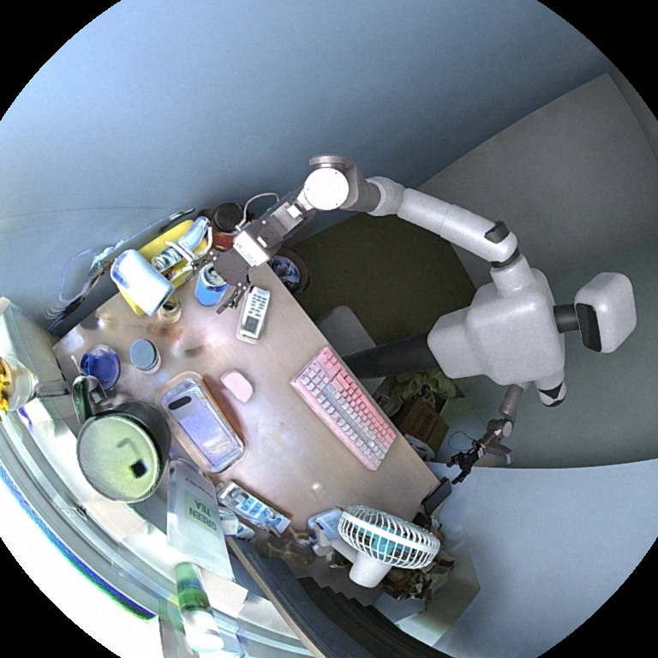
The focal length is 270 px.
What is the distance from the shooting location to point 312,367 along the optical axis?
654mm

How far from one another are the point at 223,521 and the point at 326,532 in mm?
271

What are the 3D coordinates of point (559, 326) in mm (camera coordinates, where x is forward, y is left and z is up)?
(470, -547, 7)

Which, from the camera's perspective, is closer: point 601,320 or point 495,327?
point 601,320

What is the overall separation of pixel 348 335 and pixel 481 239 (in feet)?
3.072

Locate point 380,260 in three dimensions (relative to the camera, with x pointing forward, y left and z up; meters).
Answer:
(2.077, -0.416, 0.553)

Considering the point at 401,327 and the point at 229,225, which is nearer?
the point at 229,225

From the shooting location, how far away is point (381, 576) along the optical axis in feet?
1.164

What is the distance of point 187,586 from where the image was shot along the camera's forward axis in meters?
0.222

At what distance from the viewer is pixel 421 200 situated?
1.844ft

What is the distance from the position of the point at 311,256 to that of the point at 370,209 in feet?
4.094

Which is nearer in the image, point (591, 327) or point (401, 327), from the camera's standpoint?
point (591, 327)

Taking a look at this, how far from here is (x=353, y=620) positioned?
0.375m

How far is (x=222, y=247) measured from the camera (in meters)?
0.564

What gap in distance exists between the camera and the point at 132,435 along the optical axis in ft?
0.843

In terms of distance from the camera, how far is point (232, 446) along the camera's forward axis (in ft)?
1.619

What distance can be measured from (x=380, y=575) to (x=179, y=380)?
0.569 meters
